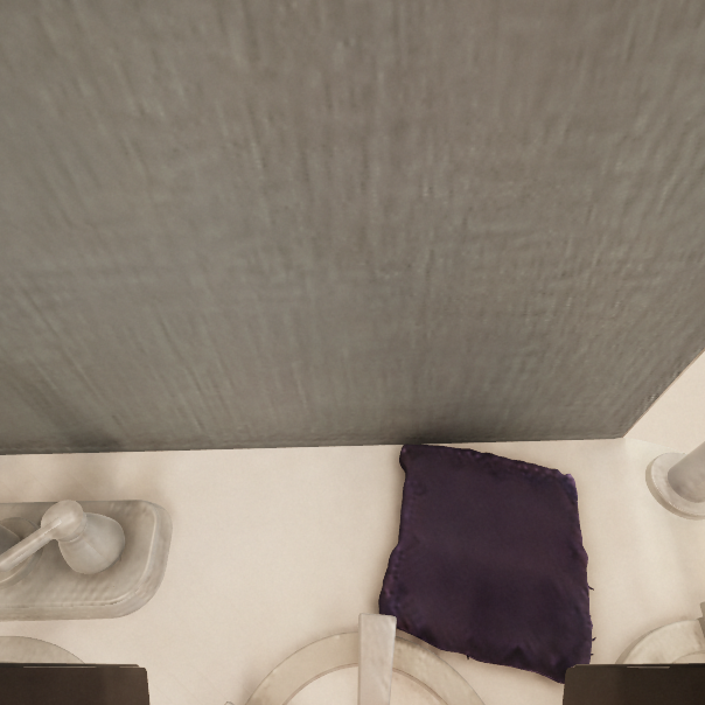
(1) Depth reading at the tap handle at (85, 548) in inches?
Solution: About 8.8 in.
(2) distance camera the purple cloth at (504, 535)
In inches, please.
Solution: About 10.4 in.
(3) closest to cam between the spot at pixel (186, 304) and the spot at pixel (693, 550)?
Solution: The spot at pixel (186, 304).
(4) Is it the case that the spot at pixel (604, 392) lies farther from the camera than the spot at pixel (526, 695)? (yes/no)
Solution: Yes.
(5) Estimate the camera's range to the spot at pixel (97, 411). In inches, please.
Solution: About 10.6 in.
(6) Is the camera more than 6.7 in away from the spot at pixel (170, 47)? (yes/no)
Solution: No.
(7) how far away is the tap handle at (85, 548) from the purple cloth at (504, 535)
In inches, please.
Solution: About 8.5 in.
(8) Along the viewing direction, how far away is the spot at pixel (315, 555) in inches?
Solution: About 10.4 in.
